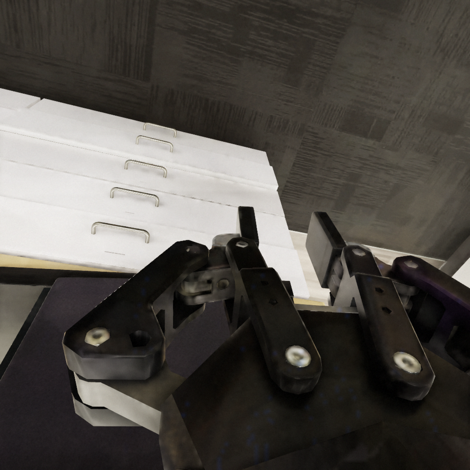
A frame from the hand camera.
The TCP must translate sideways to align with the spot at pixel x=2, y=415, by 250 millimeters to the left.
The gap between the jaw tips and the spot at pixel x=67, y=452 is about 303 millimeters.
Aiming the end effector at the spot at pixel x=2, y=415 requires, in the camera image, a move down.
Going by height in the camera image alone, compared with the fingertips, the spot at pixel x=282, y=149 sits higher.
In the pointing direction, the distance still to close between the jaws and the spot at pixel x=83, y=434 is 38 millimeters.
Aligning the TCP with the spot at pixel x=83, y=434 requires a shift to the left.
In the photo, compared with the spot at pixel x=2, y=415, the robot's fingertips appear higher.
